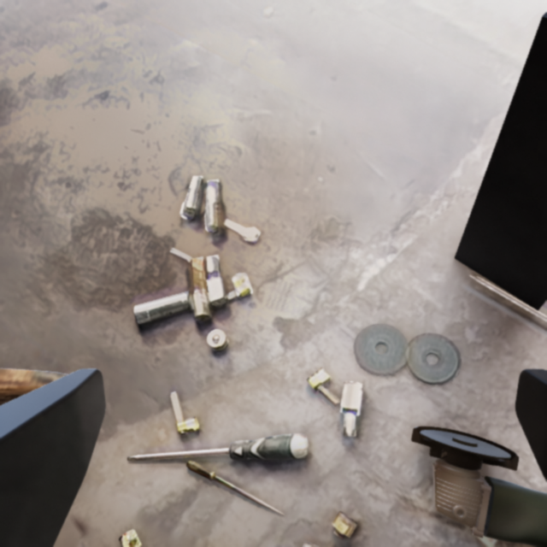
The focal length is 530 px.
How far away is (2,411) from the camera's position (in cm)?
8.6

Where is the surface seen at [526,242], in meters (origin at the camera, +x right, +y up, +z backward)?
(0.320, 0.040, -0.671)

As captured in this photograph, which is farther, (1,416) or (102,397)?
(102,397)

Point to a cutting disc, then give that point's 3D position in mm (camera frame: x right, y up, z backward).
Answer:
(417,359), at (206, -123, -756)

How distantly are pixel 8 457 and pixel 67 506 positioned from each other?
0.075 ft

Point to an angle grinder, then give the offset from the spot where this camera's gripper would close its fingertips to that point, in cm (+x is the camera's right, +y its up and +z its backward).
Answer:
[451,476], offset (20.1, -21.2, -50.8)

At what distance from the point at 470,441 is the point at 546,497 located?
0.099m

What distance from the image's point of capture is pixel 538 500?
23.80 inches

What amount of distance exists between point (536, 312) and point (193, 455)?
1.699ft

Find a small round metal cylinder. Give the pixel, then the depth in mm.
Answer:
[220, 338], 793 mm

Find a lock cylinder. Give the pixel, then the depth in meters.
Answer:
(325, 377), 0.743 meters

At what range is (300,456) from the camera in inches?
27.35

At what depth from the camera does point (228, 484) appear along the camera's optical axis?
705 millimetres

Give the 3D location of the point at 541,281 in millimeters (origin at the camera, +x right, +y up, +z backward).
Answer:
(359, -11, -709)

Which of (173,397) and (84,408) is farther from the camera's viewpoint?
(173,397)

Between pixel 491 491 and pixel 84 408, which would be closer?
pixel 84 408

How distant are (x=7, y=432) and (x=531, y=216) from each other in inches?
25.89

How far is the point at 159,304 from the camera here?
82.5cm

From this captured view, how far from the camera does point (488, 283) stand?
30.45 inches

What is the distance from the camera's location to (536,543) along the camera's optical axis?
1.957ft

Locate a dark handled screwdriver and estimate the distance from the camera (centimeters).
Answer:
(282, 449), 69.4 centimeters

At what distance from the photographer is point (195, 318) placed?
2.690 ft
